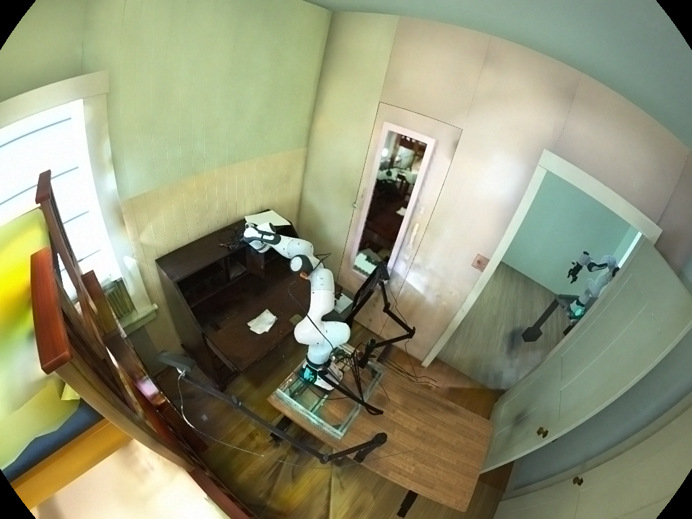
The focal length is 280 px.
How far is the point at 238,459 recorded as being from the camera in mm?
1527

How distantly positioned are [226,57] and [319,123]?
0.983 meters

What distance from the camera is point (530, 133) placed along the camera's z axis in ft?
4.109

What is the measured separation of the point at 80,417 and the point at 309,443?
5.823ft

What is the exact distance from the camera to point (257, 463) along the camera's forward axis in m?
1.540

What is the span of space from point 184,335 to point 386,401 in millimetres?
1476

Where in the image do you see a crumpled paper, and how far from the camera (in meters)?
[255,325], 1.581 meters

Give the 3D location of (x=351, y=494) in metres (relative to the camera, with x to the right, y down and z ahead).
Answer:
(0.036, 1.657, 1.477)

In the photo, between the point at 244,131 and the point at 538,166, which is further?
the point at 244,131

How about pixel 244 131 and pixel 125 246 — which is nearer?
pixel 125 246

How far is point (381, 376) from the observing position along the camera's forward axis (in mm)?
1500

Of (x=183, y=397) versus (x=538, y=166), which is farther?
(x=183, y=397)

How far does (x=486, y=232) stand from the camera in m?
1.685

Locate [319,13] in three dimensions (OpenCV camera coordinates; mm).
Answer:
(-186, -1766, 1441)

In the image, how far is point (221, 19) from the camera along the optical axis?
99.1 centimetres

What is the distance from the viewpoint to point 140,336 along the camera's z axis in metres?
1.584

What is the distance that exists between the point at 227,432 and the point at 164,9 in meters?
2.630

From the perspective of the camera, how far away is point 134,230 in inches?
49.70
